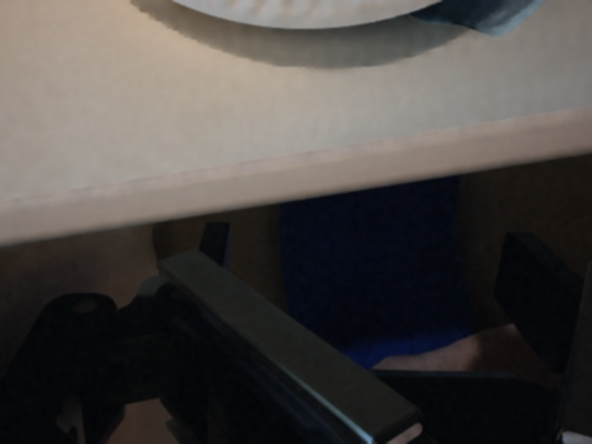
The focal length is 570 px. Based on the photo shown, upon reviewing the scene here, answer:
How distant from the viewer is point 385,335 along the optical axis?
20.7 cm

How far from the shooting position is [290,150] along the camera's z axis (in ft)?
0.725

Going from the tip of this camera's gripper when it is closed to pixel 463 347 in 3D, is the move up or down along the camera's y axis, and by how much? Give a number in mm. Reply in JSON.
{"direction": "down", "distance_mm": 37}

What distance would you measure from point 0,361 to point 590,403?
99 millimetres

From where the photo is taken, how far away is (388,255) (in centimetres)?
20.3

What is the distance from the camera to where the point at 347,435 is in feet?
0.247

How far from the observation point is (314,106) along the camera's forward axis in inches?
8.63

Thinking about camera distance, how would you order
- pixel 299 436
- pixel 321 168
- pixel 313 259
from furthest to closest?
pixel 313 259 > pixel 299 436 > pixel 321 168

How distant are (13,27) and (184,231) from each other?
10.0 centimetres

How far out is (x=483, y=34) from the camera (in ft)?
0.718

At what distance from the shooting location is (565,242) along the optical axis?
22.7 cm

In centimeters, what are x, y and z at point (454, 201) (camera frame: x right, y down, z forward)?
(5.5, -0.7, 20.3)

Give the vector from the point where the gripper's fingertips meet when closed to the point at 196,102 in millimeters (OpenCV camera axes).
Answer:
(-57, -52, 44)

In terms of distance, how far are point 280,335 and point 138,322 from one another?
38mm

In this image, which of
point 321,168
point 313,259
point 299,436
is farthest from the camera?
point 313,259

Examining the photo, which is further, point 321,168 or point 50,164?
point 50,164

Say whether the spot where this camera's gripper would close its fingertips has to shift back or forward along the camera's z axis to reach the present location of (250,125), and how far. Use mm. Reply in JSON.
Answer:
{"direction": "forward", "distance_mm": 46}

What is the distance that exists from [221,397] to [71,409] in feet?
0.079

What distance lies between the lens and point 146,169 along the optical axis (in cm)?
21.9

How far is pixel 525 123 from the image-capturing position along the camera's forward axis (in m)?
0.062

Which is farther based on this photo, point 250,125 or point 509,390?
point 250,125

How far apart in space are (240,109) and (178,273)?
0.123 metres

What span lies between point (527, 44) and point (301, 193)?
0.629 ft

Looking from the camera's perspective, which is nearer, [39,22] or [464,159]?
[464,159]

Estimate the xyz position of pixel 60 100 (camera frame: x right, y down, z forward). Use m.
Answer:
(-0.090, -0.046, 0.215)

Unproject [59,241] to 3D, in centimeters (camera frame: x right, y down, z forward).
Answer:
(-5.0, 0.4, 11.9)

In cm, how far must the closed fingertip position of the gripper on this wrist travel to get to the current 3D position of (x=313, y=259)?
3.2
